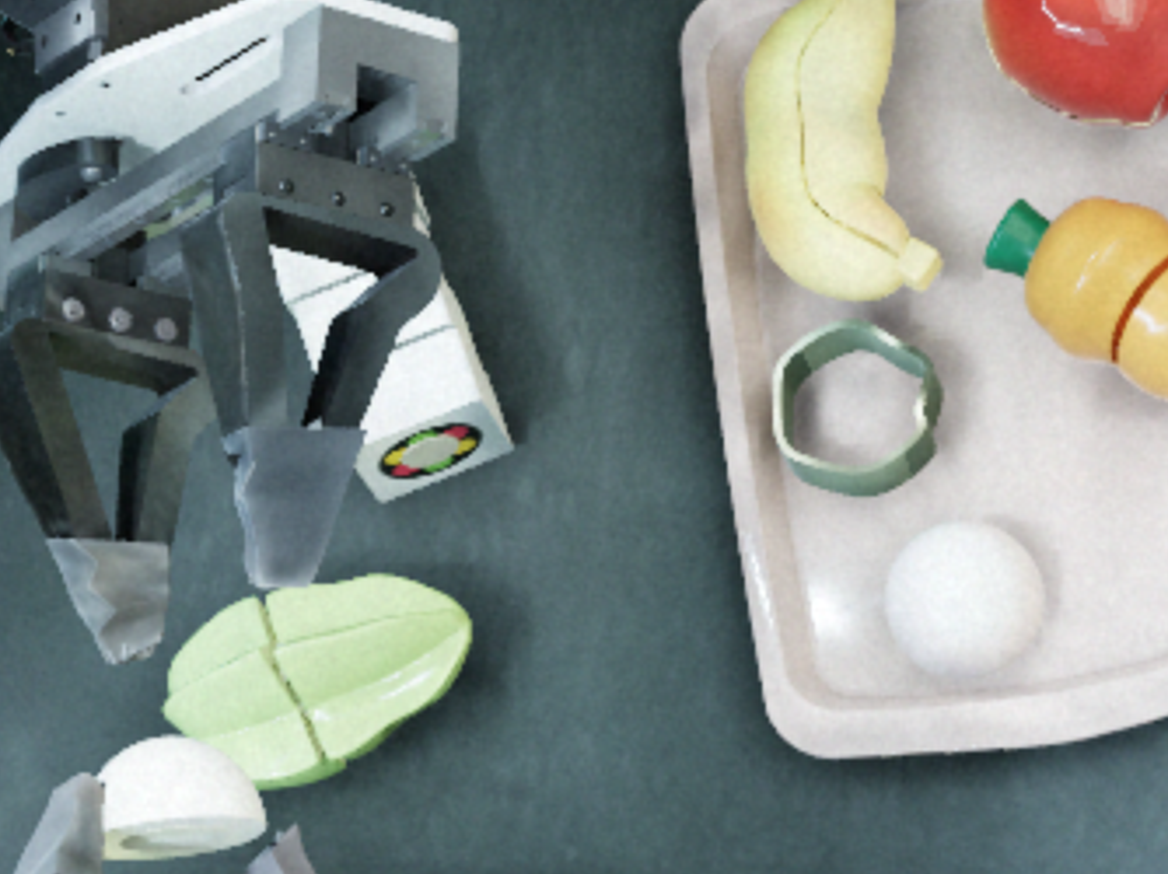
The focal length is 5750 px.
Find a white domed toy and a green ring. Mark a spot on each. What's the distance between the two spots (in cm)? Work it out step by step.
White domed toy: pixel (169, 774), depth ~ 119.6 cm
Green ring: pixel (834, 347), depth ~ 147.6 cm
Offset in the image plane ~ 17.2 cm
Depth offset = 147.6 - 119.6 = 28.0 cm
Distance = sqrt(offset in the image plane**2 + depth offset**2) = sqrt(17.2**2 + 28.0**2) = 32.9 cm
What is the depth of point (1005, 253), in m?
1.446
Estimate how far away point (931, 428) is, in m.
1.466
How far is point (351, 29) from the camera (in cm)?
119.5
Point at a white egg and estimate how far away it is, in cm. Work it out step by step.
Location: (987, 603)
Edges: (885, 599), (1045, 599)
Size in the image = 1045 - 885 = 160 px
True size ~ 4.0 cm
Distance = focal length * true size / size in the image = 5750 * 4.0 / 160 = 143.8 cm
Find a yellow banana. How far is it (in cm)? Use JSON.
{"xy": [844, 57], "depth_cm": 147.7}
